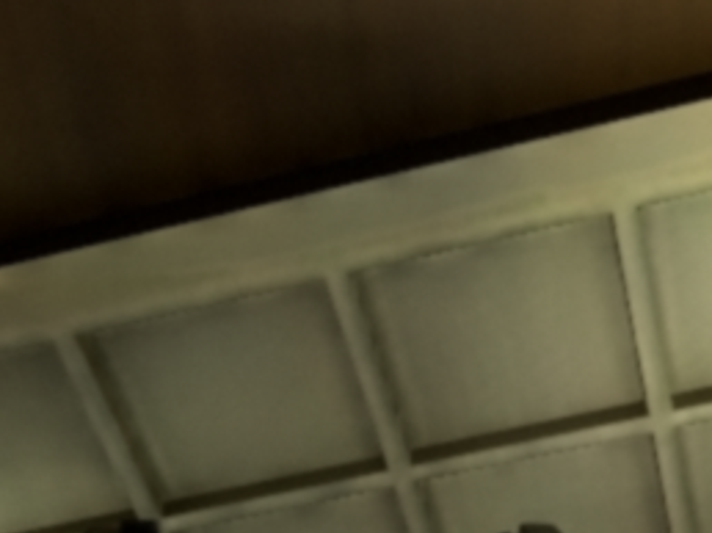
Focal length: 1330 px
* **the point at (556, 410) z-depth:** 14.6 centimetres
* **distance camera to the point at (56, 247):** 13.1 centimetres
* **camera range to the point at (213, 186):** 13.3 centimetres
* **sensor-to-point at (387, 186) distance:** 12.7 centimetres
* **depth to the point at (669, 412):** 14.4 centimetres
* **depth to the point at (470, 59):** 12.7 centimetres
* **measured depth of the point at (205, 136):** 13.0 centimetres
